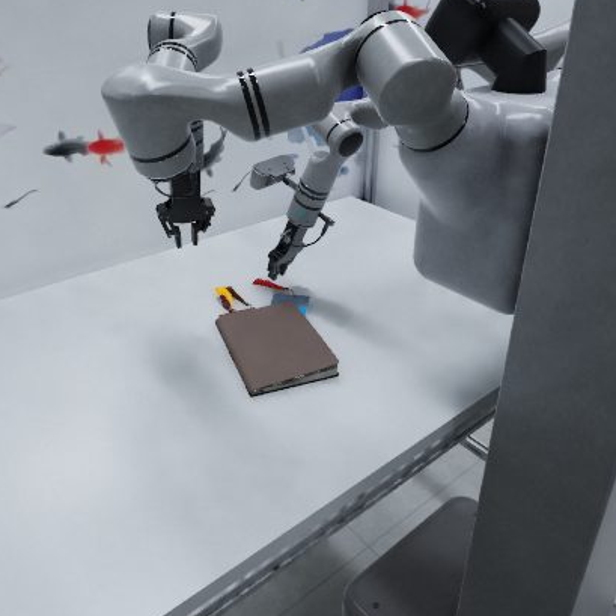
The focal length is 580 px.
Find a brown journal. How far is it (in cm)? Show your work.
Pixel: (288, 344)
Edges: (232, 358), (320, 335)
Size in the image = √((320 - 232)² + (358 - 335)²) = 91 px
Physical size ≈ 15.1 cm
Distance from the camera = focal length × physical size / size in the image = 580 × 15.1 / 91 = 96.2 cm
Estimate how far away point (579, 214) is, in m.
0.608
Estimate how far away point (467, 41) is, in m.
0.723
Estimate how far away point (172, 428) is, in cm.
81.0
